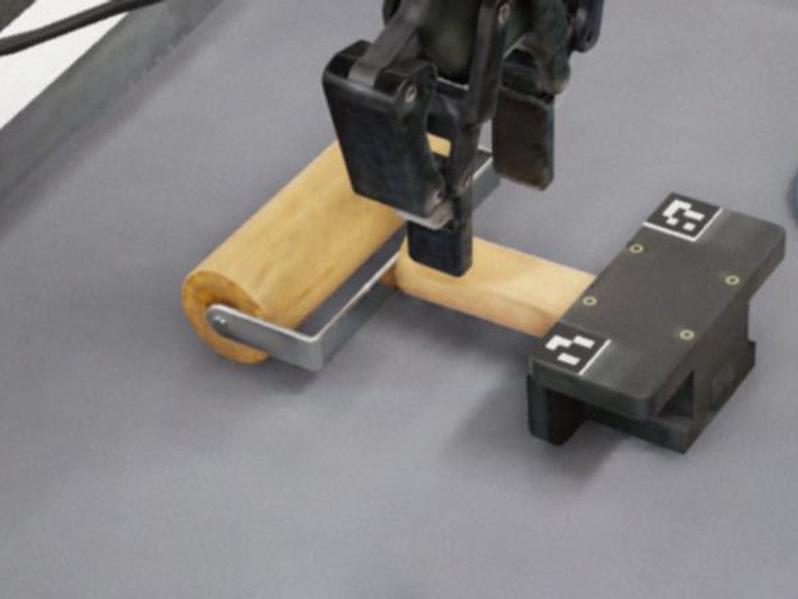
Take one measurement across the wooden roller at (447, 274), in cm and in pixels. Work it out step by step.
Physical span ~ 18.2 cm
Opposite edges: (248, 221), (754, 356)
Span in the image = sqrt((754 - 248)**2 + (356 - 221)**2) = 524 px
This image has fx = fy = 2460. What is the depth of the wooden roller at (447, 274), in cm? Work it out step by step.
Depth = focal length * physical span / span in the image = 2460 * 18.2 / 524 = 85.4 cm
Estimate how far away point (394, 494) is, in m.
0.809
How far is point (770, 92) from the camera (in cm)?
97.8
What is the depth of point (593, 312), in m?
0.810
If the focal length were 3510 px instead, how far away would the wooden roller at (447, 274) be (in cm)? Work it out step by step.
Depth = focal length * physical span / span in the image = 3510 * 18.2 / 524 = 121.9 cm
